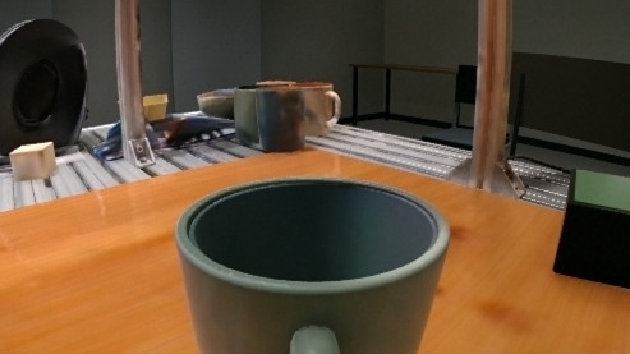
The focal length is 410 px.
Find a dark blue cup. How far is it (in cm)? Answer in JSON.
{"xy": [283, 133], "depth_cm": 58.7}
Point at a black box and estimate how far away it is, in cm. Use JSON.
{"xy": [614, 238], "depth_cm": 22.7}
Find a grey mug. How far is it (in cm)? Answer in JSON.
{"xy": [361, 265], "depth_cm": 15.9}
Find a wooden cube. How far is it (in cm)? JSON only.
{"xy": [30, 168], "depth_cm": 46.4}
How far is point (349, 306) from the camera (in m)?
0.086
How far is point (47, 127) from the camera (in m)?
0.569
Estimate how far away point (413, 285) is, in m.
0.092
